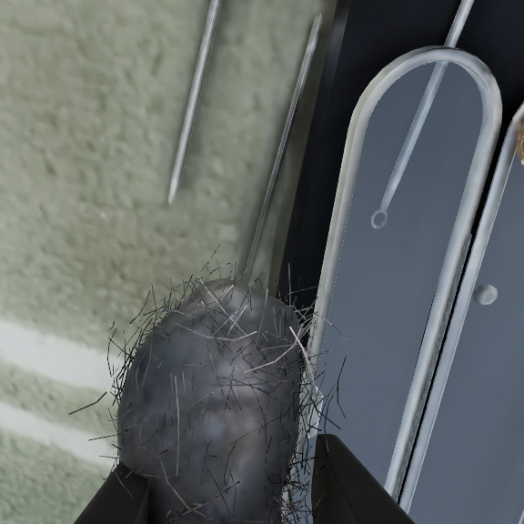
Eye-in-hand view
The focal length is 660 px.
How much approach distance remains between the fingertips and the long steel needle at [186, 140]? Tell me briefly.
Answer:
About 6.4 cm, forward only.
Homework: given the wrist camera view, must the robot's hand move up or down to point directly at the long steel needle at [186, 140]? Tell me briefly.
Answer:
Up, in its own frame.
Forward distance along the approach axis, fingertips to the thin metal rod at [457, 33]? Tell me briefly.
Answer:
Estimated 4.2 cm.
Left or right of the claw is the thin metal rod at [457, 33]? Tell me briefly.
Answer:
Right, judging by the image.
Left or right: where is the long steel needle at [186, 140] relative to the jaws? Tell me briefly.
Answer:
Should be left.
